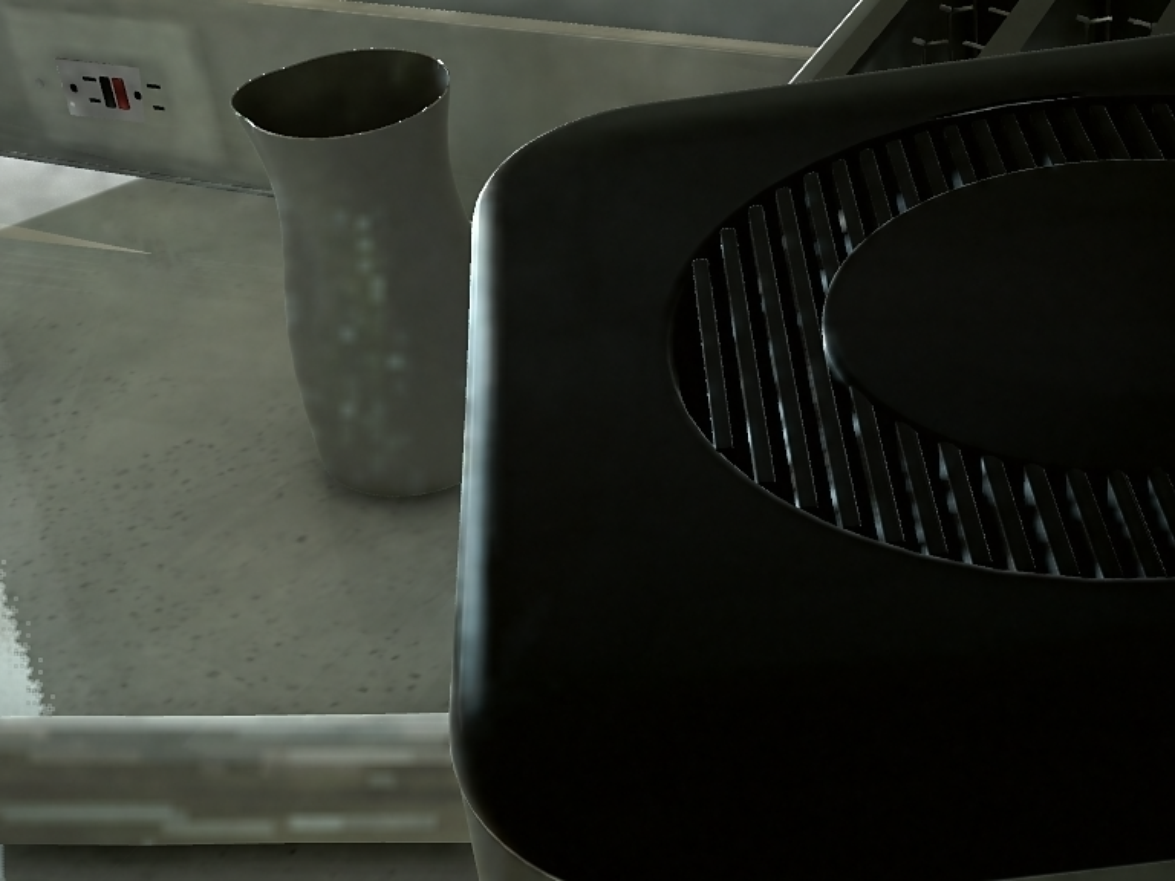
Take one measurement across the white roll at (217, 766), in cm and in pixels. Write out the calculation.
Actual size ≈ 4.1 cm
Opposite edges: (217, 716), (218, 844)
Apparent size = √((218 − 217)² + (844 − 716)²) = 128 px
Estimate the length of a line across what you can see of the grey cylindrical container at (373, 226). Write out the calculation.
Actual size ≈ 17.6 cm
Opposite edges: (331, 53), (437, 490)
Apparent size = √((437 − 331)² + (490 − 53)²) = 450 px
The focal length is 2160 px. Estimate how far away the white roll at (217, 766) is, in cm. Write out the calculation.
Depth = focal length × actual size ÷ apparent size = 2160 × 4.1 ÷ 128 = 69.2 cm
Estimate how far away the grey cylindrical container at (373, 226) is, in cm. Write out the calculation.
Depth = focal length × actual size ÷ apparent size = 2160 × 17.6 ÷ 450 = 84.5 cm
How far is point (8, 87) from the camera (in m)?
1.149
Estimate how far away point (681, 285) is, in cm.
29.5
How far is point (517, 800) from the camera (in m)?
0.220
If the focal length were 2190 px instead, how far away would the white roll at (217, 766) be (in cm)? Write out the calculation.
Depth = focal length × actual size ÷ apparent size = 2190 × 4.1 ÷ 128 = 70.1 cm
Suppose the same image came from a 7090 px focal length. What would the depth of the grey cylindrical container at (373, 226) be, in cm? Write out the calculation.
Depth = focal length × actual size ÷ apparent size = 7090 × 17.6 ÷ 450 = 277.3 cm
